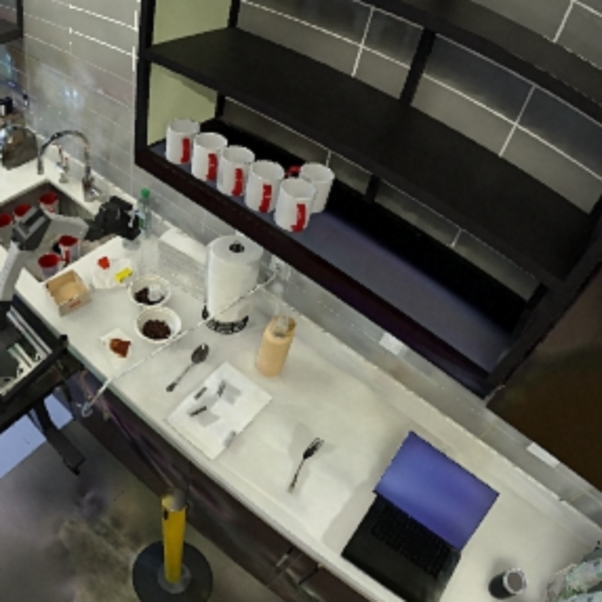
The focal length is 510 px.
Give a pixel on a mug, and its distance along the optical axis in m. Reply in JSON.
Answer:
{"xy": [207, 165], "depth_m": 1.205}

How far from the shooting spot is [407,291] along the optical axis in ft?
3.711

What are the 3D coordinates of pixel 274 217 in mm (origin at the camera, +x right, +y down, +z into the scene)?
(-61, -196, 1187)

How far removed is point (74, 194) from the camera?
2.080 metres

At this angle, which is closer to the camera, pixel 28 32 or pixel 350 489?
pixel 350 489

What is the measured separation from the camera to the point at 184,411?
1514 mm

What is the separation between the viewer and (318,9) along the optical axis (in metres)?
1.111

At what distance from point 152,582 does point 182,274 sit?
1.272m

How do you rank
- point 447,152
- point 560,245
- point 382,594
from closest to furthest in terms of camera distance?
point 560,245
point 447,152
point 382,594

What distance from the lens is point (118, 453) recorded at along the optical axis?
201.9 cm

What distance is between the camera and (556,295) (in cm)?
81.3

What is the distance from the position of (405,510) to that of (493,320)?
677 mm

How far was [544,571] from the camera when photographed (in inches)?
54.57

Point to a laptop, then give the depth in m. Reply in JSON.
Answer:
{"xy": [422, 514], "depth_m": 1.427}

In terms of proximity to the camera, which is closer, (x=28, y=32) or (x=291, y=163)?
(x=291, y=163)

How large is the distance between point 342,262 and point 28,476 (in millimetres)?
1838

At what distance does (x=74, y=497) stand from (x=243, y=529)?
0.934 meters

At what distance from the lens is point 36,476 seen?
202.9 cm

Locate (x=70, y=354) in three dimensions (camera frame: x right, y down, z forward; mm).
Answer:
(-781, 179, 1596)
